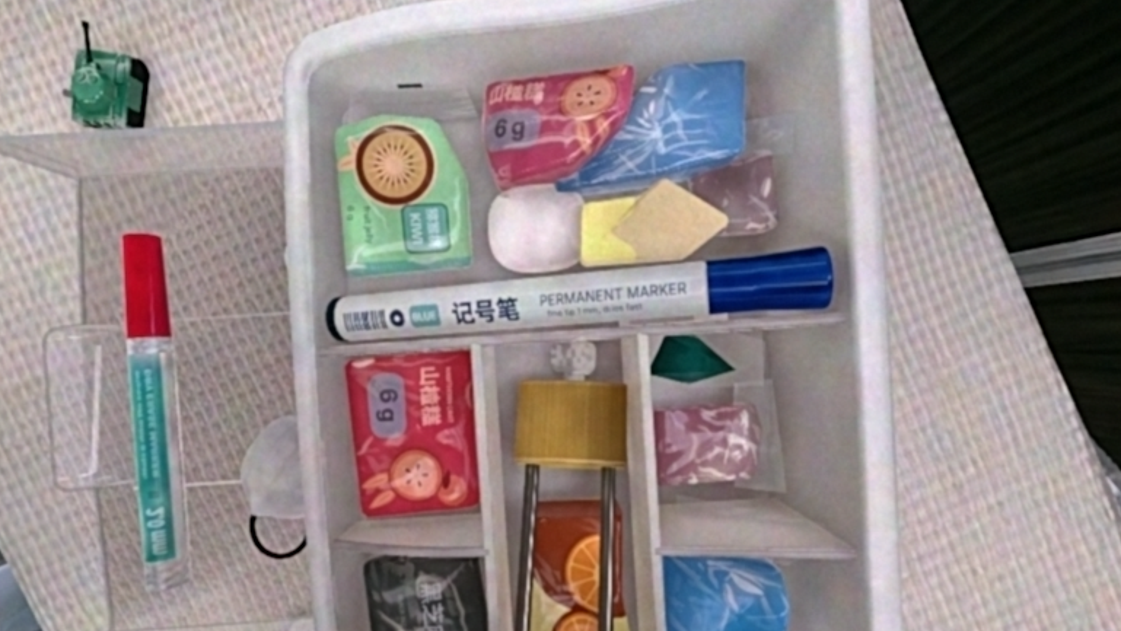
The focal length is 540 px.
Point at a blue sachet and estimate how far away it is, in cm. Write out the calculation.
Pixel: (663, 127)
Edge pixels: (658, 70), (680, 182)
Span in the image = sqrt((680 - 658)^2 + (182 - 70)^2) = 114 px
True span: about 3.4 cm
Depth = focal length * true span / span in the image = 540 * 3.4 / 114 = 16.1 cm
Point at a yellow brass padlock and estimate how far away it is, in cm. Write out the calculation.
Pixel: (566, 429)
Edge pixels: (519, 567), (613, 569)
Span in the image = sqrt((613 - 519)^2 + (569 - 567)^2) = 94 px
True span: about 2.7 cm
Depth = focal length * true span / span in the image = 540 * 2.7 / 94 = 15.5 cm
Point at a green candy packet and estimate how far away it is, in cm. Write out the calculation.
Pixel: (389, 134)
Edge pixels: (402, 84), (418, 272)
Span in the image = sqrt((418 - 402)^2 + (272 - 84)^2) = 189 px
True span: about 5.9 cm
Depth = focal length * true span / span in the image = 540 * 5.9 / 189 = 16.9 cm
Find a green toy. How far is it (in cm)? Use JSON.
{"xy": [98, 75], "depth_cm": 33.8}
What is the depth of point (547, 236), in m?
0.167
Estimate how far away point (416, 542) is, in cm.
15.6
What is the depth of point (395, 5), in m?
0.366
